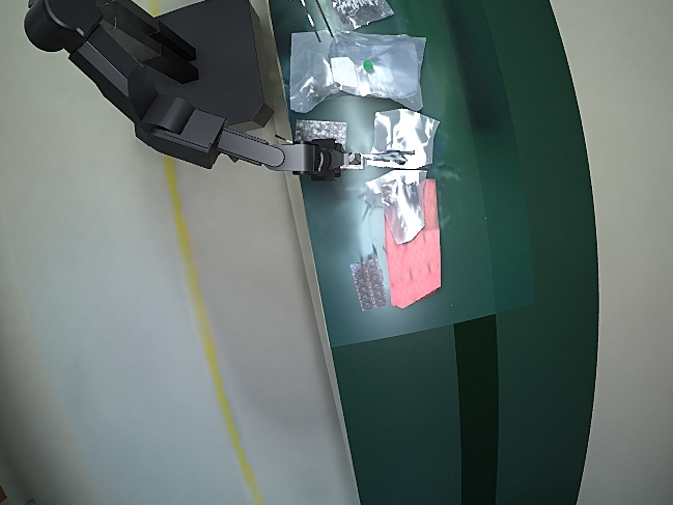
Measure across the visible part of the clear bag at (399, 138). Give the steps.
Real span: about 15.6 cm
Endpoints: (374, 134), (433, 144)
Span in the image = sqrt((433 - 374)^2 + (144 - 134)^2) = 60 px
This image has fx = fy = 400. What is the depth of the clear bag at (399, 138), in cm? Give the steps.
Distance from the camera = focal length * real span / span in the image = 400 * 15.6 / 60 = 104.0 cm
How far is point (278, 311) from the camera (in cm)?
187.4
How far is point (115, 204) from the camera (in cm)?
191.3
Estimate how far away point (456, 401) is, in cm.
105.8
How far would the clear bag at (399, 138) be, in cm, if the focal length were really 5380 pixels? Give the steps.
Distance from the camera = focal length * real span / span in the image = 5380 * 15.6 / 60 = 1398.8 cm
